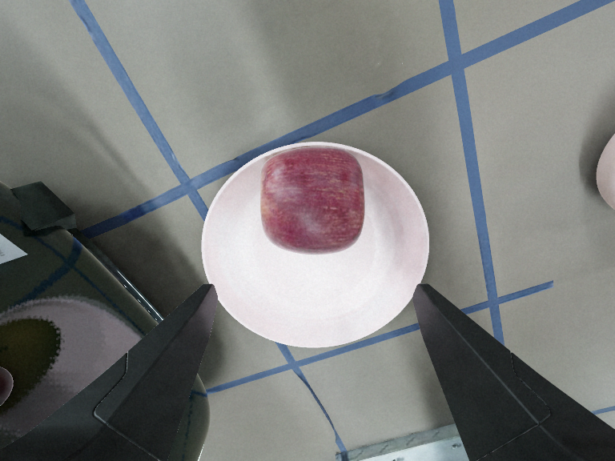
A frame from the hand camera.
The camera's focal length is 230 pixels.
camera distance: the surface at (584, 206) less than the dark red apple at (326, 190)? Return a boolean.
false
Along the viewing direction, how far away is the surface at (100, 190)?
21.2cm
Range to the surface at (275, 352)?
28.0cm
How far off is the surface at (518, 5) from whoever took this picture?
16.7cm
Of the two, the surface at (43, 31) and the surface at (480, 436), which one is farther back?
the surface at (43, 31)
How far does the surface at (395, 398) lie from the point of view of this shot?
30.9cm
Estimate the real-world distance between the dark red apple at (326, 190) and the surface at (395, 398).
32.1cm
